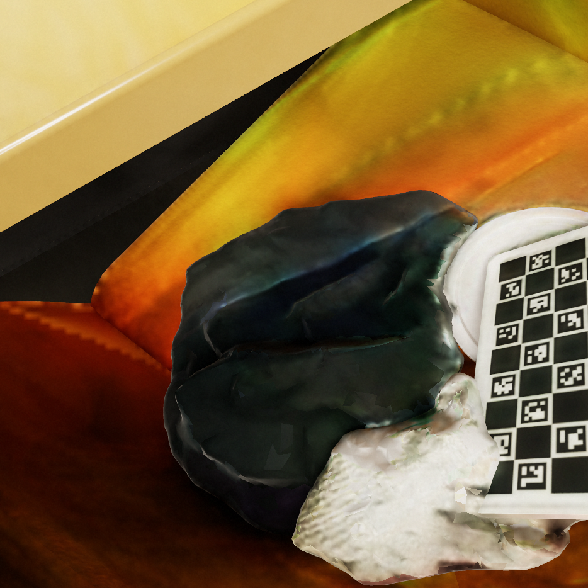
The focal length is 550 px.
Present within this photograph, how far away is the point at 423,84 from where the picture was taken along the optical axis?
503 mm

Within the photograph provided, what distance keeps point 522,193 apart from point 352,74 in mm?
193

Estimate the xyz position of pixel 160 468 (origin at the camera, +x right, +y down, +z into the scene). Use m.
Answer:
(-0.080, 0.104, 0.325)

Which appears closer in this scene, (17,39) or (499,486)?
(17,39)

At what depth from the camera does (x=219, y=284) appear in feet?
1.223

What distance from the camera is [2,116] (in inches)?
5.66

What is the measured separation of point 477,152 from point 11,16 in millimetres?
397

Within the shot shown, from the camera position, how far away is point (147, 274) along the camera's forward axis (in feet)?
1.595

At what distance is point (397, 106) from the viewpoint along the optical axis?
0.499 metres

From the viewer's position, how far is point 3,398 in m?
0.308

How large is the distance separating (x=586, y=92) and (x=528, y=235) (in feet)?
0.504

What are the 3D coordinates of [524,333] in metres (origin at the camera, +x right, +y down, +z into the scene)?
(0.149, 0.026, 0.358)

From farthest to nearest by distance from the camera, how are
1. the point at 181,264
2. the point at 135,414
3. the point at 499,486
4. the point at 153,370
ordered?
the point at 181,264 → the point at 153,370 → the point at 135,414 → the point at 499,486

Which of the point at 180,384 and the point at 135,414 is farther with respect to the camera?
the point at 135,414

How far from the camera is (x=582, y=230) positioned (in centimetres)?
38.1

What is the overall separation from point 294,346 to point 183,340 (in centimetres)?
7.4

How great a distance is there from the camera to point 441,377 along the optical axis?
363mm
